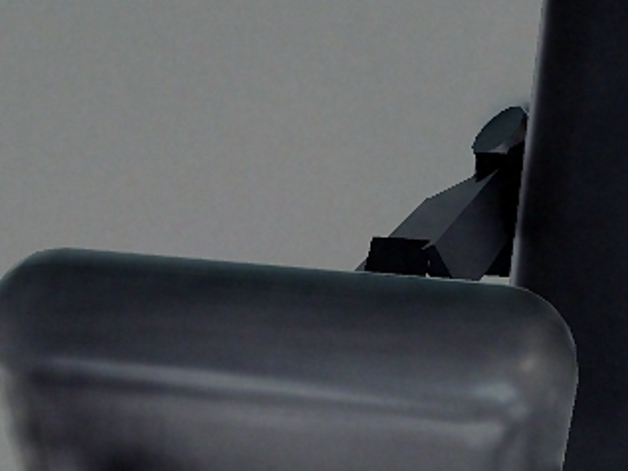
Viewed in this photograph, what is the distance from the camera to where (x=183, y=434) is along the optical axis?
13.0cm

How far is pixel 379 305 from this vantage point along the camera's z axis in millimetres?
125

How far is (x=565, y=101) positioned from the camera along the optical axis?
1.199 ft

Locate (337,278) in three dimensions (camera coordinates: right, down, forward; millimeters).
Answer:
(3, 5, 130)

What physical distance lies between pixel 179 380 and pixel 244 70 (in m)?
0.776

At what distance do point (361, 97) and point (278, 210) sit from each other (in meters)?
0.138

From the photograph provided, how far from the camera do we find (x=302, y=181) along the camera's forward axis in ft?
3.089

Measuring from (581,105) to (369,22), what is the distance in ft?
1.644

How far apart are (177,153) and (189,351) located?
831 mm

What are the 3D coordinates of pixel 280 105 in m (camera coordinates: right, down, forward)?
(-0.027, -0.106, 0.900)

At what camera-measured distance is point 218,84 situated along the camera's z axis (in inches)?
35.33

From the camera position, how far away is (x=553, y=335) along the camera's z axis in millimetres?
124

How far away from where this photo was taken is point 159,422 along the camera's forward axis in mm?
130

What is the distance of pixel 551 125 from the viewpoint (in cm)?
37.6

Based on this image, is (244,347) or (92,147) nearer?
(244,347)

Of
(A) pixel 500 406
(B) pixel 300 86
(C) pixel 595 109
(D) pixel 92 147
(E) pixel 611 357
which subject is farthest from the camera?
(D) pixel 92 147

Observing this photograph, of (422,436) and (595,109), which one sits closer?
(422,436)

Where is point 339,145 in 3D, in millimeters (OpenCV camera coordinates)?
(21, -75, 914)

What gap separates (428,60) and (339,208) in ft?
0.538

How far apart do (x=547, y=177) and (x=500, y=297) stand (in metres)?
0.269

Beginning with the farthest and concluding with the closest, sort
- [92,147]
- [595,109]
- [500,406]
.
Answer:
[92,147]
[595,109]
[500,406]

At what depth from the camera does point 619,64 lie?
0.346 metres
